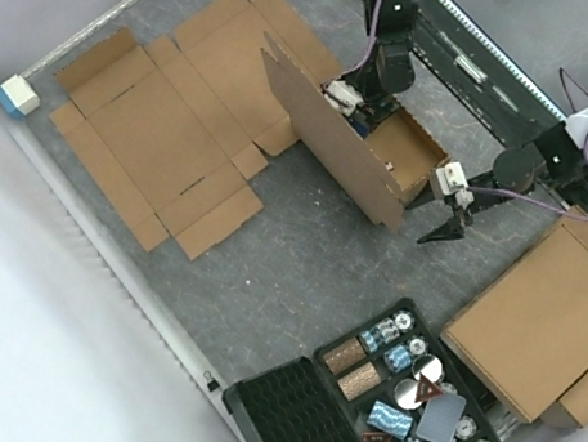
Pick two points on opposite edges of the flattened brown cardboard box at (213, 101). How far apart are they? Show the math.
True size ≈ 53.7 cm
Edge pixels: (98, 185), (312, 31)
Size in the image = sqrt((312 - 98)^2 + (185 - 31)^2) = 264 px
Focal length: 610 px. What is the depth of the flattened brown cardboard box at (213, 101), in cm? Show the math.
Distance = focal length * true size / size in the image = 610 * 53.7 / 264 = 124.1 cm
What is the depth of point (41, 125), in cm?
125.4
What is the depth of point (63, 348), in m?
0.69
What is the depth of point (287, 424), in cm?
94.8
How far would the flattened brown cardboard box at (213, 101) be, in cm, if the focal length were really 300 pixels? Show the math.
Distance = focal length * true size / size in the image = 300 * 53.7 / 264 = 61.0 cm
